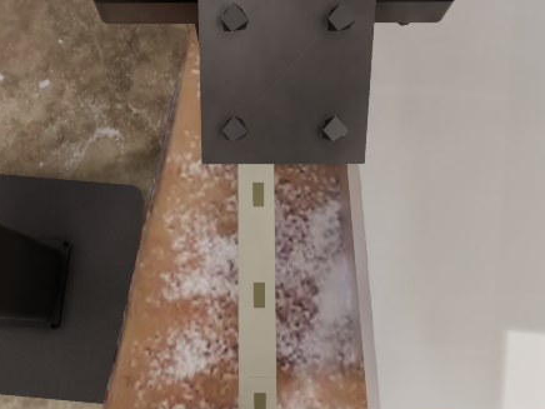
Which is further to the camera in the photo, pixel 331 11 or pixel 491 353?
pixel 491 353

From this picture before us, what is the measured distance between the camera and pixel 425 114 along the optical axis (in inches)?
7.32

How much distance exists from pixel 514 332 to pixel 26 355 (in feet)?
3.240

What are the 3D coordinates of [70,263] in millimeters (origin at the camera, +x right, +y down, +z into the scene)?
(-450, 132, 953)

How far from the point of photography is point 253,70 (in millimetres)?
74

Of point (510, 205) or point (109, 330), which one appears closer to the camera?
point (510, 205)

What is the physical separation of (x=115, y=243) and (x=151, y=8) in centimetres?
94.8

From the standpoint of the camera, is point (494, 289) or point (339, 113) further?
point (494, 289)

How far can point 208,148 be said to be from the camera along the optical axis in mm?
75

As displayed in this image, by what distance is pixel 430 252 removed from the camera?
0.570 feet

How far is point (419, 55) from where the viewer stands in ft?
0.627

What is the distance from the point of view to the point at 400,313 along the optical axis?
0.168m

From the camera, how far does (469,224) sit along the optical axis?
177 mm

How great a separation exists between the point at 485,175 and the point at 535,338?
63mm

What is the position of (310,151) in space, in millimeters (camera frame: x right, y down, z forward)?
(6, -8, 76)

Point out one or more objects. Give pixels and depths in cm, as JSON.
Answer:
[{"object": "off-white trim strip", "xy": [254, 367], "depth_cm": 14.9}]

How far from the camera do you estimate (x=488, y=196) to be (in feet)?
0.591

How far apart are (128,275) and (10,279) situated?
26.2 cm
